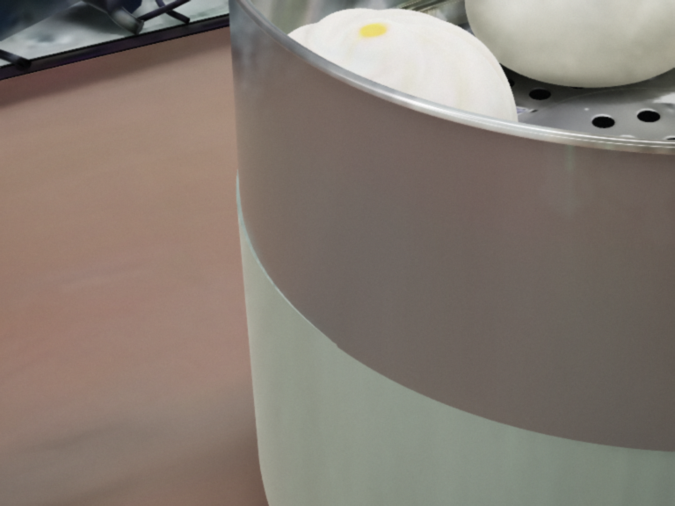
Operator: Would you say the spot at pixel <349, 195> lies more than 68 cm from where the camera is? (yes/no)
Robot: no
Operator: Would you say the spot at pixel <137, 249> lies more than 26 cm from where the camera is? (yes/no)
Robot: yes
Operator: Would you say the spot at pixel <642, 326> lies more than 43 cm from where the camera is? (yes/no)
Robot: no
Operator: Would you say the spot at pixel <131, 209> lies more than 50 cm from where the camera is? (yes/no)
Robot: yes
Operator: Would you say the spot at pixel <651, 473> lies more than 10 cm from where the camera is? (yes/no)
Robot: yes
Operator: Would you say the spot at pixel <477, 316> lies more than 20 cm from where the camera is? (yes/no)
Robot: yes
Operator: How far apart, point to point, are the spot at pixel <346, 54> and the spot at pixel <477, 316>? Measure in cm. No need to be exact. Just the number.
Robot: 10
